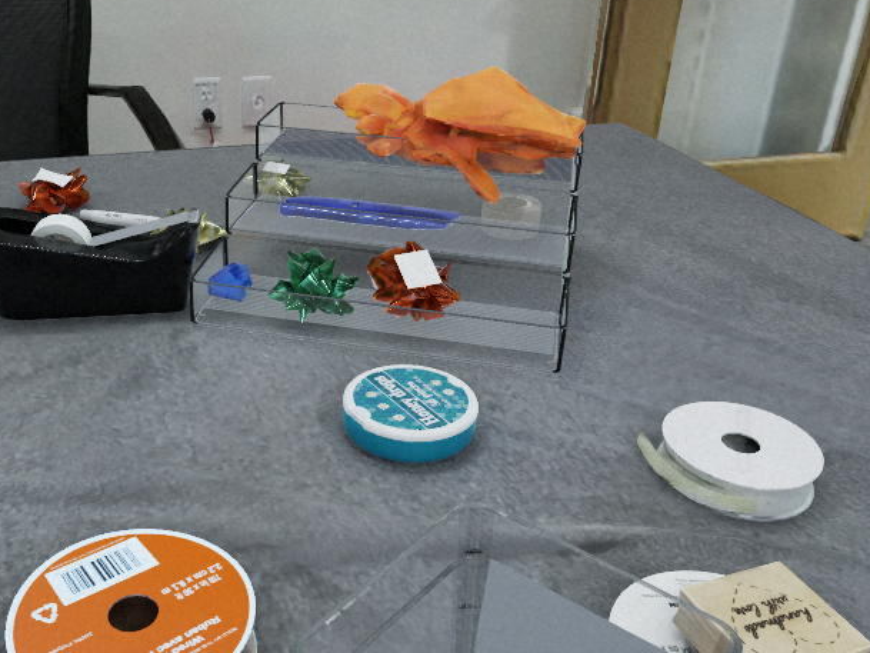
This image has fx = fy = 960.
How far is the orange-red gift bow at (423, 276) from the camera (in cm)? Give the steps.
Actual size ≈ 5.3 cm
Opposite edges: (376, 288), (449, 270)
Apparent size = √((449 − 376)² + (288 − 270)²) = 75 px
Depth = focal length × actual size / apparent size = 960 × 5.3 / 75 = 67.8 cm
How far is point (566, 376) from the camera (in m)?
0.622
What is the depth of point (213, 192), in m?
0.909
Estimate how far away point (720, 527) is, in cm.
49.1
